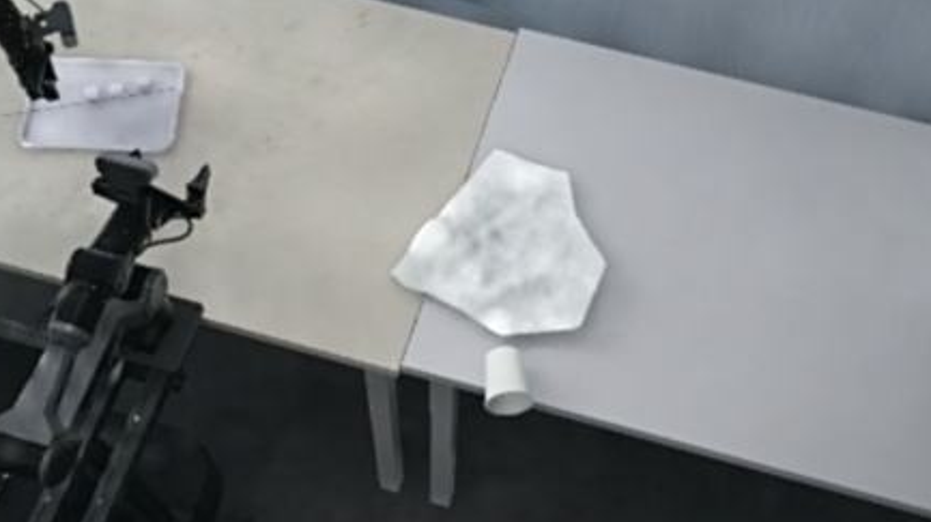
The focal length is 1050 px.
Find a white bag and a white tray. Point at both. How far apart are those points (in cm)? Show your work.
White bag: at (549, 258), depth ≈ 162.6 cm
White tray: at (151, 125), depth ≈ 177.2 cm
Gap in the image plane ≈ 70.1 cm
Depth gap = 177.2 - 162.6 = 14.6 cm
Straight-line distance = sqrt(gap in the image plane^2 + depth gap^2) = sqrt(70.1^2 + 14.6^2) = 71.6 cm
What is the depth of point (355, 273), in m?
1.660
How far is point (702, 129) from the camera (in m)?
1.791
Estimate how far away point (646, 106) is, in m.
1.810
